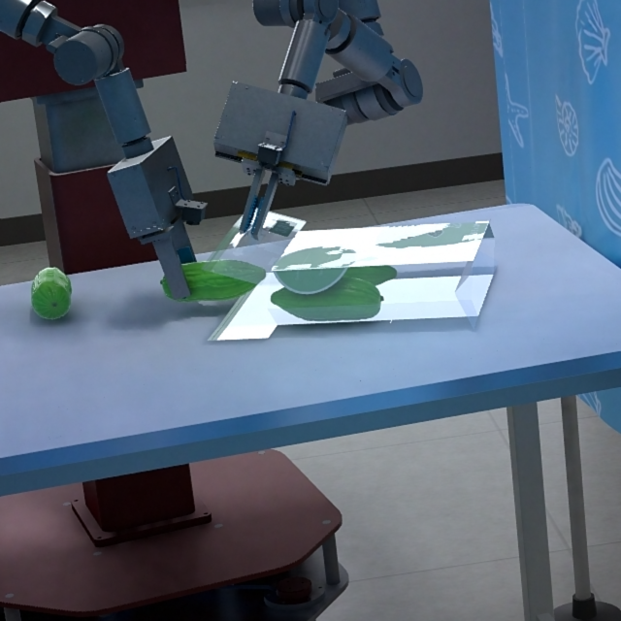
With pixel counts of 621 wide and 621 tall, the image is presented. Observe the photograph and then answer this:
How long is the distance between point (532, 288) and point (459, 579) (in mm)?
1092

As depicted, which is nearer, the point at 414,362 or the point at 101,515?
the point at 414,362

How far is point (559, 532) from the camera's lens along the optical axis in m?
3.557

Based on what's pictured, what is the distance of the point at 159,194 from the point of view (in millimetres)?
2410

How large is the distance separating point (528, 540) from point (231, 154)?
2.417 feet

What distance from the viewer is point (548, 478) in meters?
3.791

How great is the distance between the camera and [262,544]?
2.828 meters

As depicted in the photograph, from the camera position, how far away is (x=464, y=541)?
3562 mm

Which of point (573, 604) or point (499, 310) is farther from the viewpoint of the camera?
point (573, 604)

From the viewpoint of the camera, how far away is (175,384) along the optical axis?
2241mm

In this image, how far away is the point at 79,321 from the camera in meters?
2.508

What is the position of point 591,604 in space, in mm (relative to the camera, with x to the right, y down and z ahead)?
(439, 460, 3195)

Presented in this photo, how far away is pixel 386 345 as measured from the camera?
2289 mm

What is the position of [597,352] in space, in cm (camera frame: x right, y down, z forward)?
(30.7, 4.5, 219.0)

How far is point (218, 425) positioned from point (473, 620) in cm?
126.0

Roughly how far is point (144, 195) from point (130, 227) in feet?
0.143

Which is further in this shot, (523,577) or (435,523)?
(435,523)
